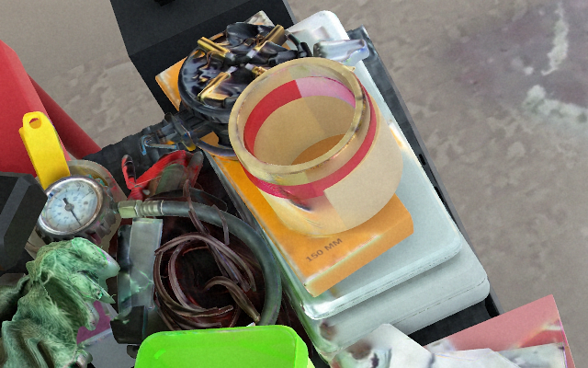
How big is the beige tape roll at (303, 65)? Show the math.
True span ≈ 9.1 cm
Edge pixels: (233, 148), (365, 95)
Span in the image = √((365 − 233)² + (148 − 95)²) = 142 px
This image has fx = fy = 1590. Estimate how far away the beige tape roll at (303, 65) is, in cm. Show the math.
Distance = focal length × true span / span in the image = 1590 × 9.1 / 142 = 101.9 cm
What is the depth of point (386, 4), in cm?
225.8
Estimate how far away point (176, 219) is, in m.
1.18
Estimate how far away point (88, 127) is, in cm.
229.3
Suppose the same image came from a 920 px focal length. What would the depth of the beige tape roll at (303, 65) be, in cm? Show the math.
Distance = focal length × true span / span in the image = 920 × 9.1 / 142 = 59.0 cm
